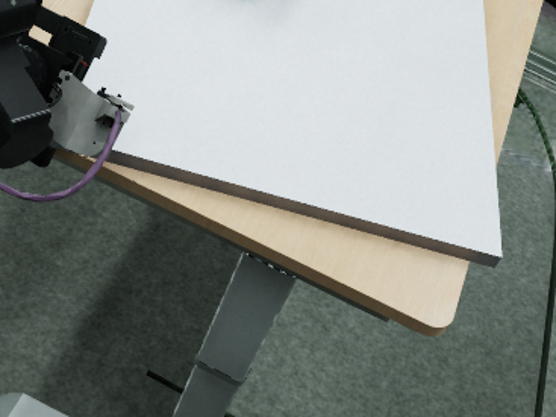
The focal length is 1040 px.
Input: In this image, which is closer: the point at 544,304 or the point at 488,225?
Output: the point at 488,225
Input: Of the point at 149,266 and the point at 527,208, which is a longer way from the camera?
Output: the point at 527,208
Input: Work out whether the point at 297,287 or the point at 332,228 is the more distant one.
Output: the point at 297,287
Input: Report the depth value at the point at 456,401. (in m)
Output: 1.84 m
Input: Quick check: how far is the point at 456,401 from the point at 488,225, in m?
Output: 0.75 m
